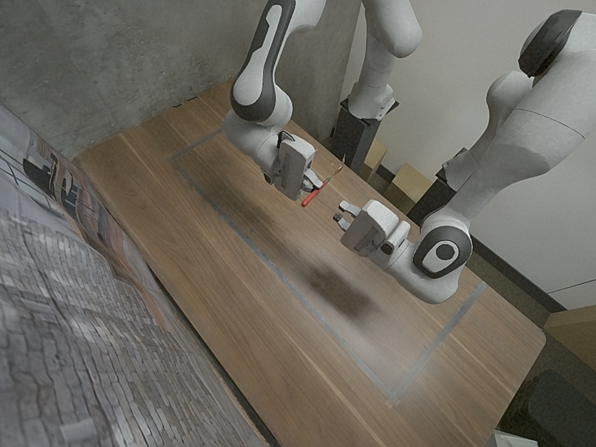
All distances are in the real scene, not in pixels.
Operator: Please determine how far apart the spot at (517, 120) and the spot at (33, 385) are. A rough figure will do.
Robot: approx 0.68 metres
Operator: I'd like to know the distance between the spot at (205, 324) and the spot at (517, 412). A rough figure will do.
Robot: Estimated: 1.51 metres.
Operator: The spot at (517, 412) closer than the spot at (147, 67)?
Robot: No
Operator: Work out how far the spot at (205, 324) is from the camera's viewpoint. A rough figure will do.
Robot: The depth is 0.77 metres.
